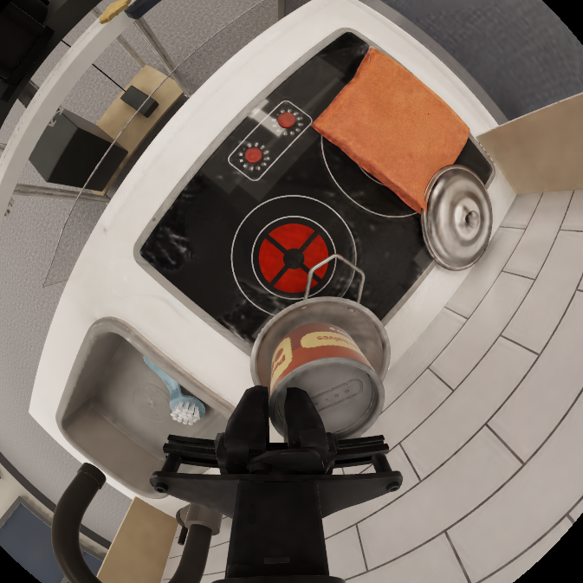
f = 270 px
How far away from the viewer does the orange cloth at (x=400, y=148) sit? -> Approx. 6.6 inches.
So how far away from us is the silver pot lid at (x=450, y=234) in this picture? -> Approx. 7.1 inches.
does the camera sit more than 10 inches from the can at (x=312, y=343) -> No.
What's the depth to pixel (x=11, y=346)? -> Approx. 33.6 inches.
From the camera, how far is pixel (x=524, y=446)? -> Approx. 3.1 inches.
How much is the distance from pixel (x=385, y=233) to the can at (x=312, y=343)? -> Approx. 4.0 inches.
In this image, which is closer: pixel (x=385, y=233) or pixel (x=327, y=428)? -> Pixel (x=327, y=428).
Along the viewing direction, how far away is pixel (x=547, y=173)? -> Approx. 5.3 inches.
